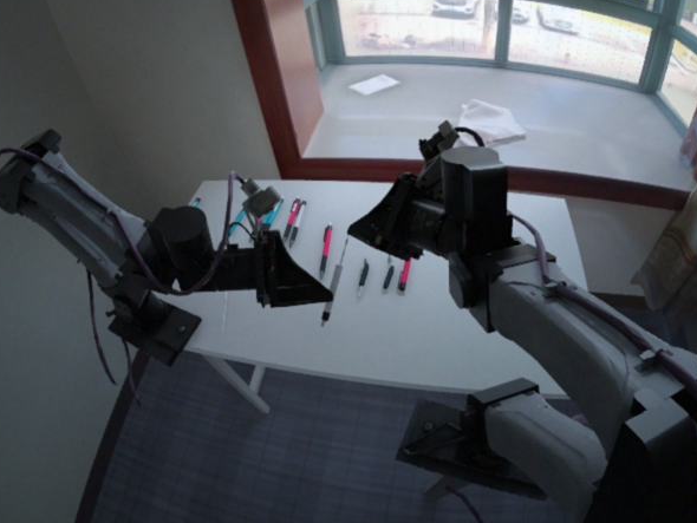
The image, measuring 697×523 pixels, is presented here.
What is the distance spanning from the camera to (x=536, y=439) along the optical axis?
24.9 cm

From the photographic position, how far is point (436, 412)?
48.7cm

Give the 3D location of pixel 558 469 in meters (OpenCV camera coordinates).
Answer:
(0.149, 0.145, 0.209)

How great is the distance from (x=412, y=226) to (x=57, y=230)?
1.640ft

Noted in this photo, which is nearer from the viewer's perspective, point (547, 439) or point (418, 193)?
point (547, 439)

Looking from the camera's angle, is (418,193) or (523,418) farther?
(418,193)

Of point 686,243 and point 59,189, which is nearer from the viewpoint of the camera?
point 59,189

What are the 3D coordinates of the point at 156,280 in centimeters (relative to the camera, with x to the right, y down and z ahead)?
(-24.2, 2.3, 43.3)

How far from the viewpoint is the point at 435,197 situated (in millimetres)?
460

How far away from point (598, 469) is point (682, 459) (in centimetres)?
9.7

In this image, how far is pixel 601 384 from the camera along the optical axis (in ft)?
0.522

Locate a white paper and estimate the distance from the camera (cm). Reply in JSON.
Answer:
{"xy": [372, 87], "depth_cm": 136.3}

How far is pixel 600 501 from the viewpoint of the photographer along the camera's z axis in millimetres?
128

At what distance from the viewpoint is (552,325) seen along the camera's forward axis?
21.2 cm

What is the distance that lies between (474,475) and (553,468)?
25.7 cm

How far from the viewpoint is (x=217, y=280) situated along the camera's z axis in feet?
1.526

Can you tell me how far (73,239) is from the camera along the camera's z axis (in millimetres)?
453

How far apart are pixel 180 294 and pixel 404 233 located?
27.9 centimetres
